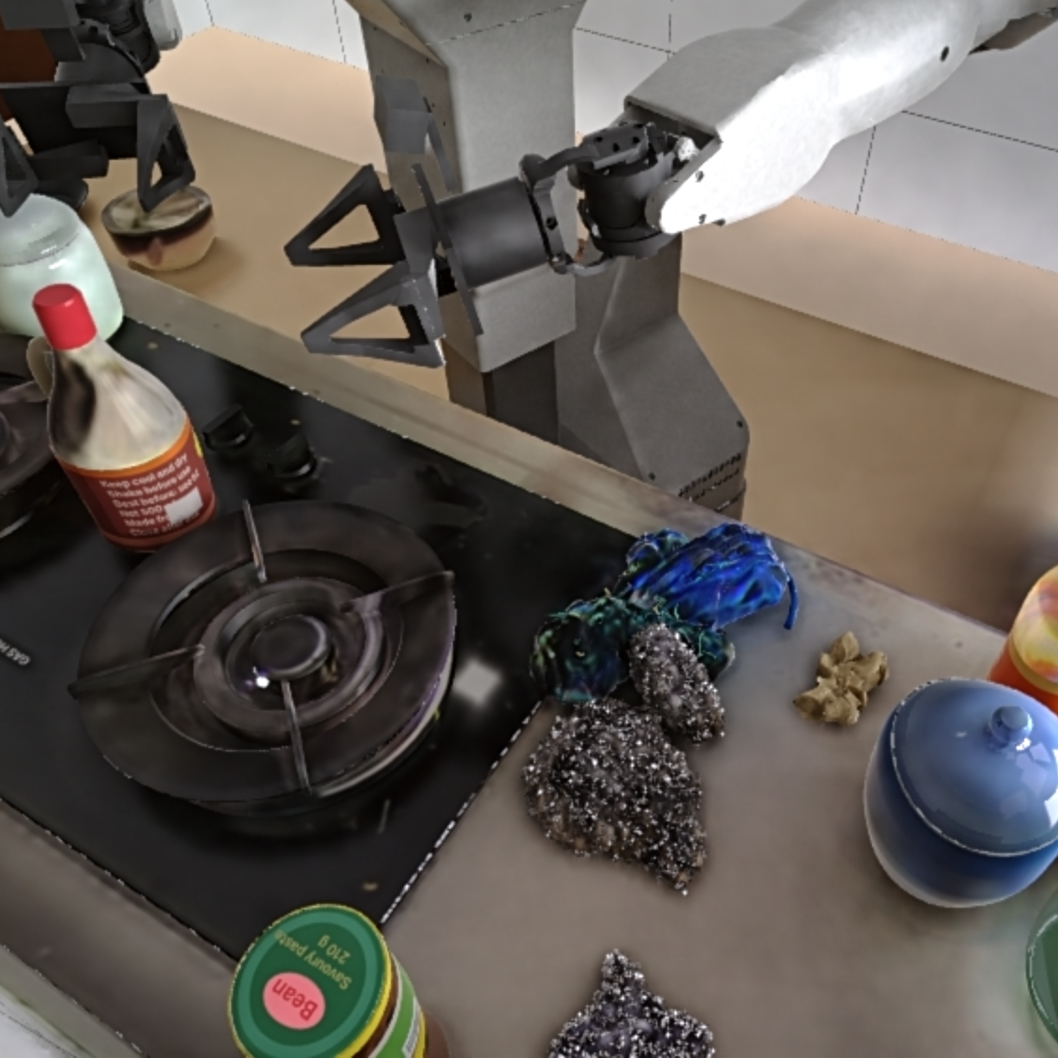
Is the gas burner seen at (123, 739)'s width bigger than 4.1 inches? yes
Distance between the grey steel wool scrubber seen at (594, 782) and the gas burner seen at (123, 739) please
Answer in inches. approximately 11.9 inches
